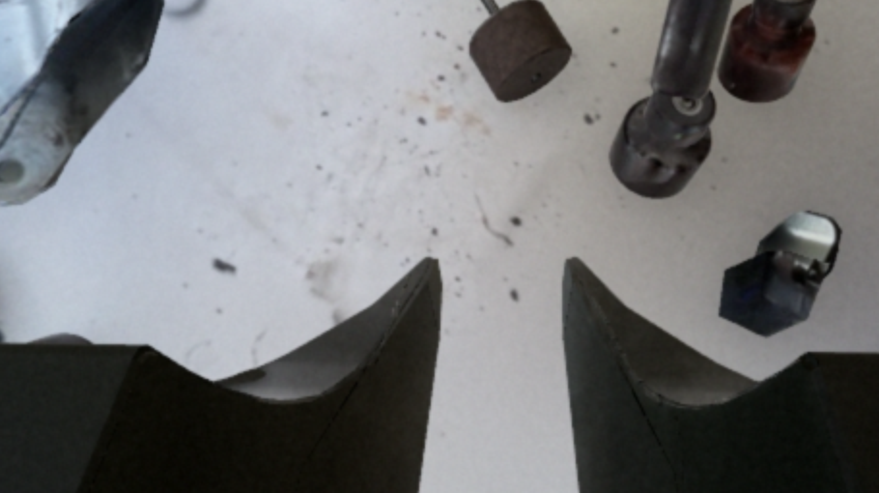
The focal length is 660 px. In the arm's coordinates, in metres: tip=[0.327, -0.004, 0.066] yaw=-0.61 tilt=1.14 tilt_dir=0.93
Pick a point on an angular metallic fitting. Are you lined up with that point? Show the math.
Angular metallic fitting: at (767, 290)
Spot straight below the gripper: (484, 313)
Offset right in the picture ~ 0.107 m
Offset up in the picture ~ 0.008 m
Picture right, in the arm's axes = (cos(yaw), sin(yaw)) = (cos(-0.61), sin(-0.61)) = (0.820, -0.573)
Picture up, in the arm's axes = (-sin(yaw), cos(yaw)) = (0.573, 0.820)
Move = offset right * picture right + offset up * picture up = 0.107 * (0.820, -0.573) + 0.008 * (0.573, 0.820) = (0.092, -0.055) m
Goal = tip + move = (0.327, -0.004) + (0.092, -0.055) = (0.419, -0.059) m
Distance to move = sqrt(0.092**2 + (-0.055)**2) = 0.107 m
Lined up (within 0.02 m)? 0.107 >= 0.02, so no
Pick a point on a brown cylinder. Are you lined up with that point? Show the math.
Brown cylinder: at (509, 33)
Spot straight below the gripper: (484, 313)
Offset right in the picture ~ 0.007 m
Offset up in the picture ~ 0.106 m
Picture right, in the arm's axes = (cos(yaw), sin(yaw)) = (cos(-0.61), sin(-0.61)) = (0.820, -0.573)
Picture up, in the arm's axes = (-sin(yaw), cos(yaw)) = (0.573, 0.820)
Move = offset right * picture right + offset up * picture up = 0.007 * (0.820, -0.573) + 0.106 * (0.573, 0.820) = (0.066, 0.083) m
Goal = tip + move = (0.327, -0.004) + (0.066, 0.083) = (0.393, 0.079) m
Distance to move = sqrt(0.066**2 + 0.083**2) = 0.106 m
Lined up (within 0.02 m)? 0.106 >= 0.02, so no
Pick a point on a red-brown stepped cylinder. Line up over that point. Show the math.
Red-brown stepped cylinder: at (764, 68)
Spot straight below the gripper: (484, 313)
Offset right in the picture ~ 0.111 m
Offset up in the picture ~ 0.100 m
Picture right, in the arm's axes = (cos(yaw), sin(yaw)) = (cos(-0.61), sin(-0.61)) = (0.820, -0.573)
Picture up, in the arm's axes = (-sin(yaw), cos(yaw)) = (0.573, 0.820)
Move = offset right * picture right + offset up * picture up = 0.111 * (0.820, -0.573) + 0.100 * (0.573, 0.820) = (0.148, 0.018) m
Goal = tip + move = (0.327, -0.004) + (0.148, 0.018) = (0.475, 0.014) m
Distance to move = sqrt(0.148**2 + 0.018**2) = 0.149 m
Lined up before the move (within 0.02 m)? 0.149 >= 0.02, so no
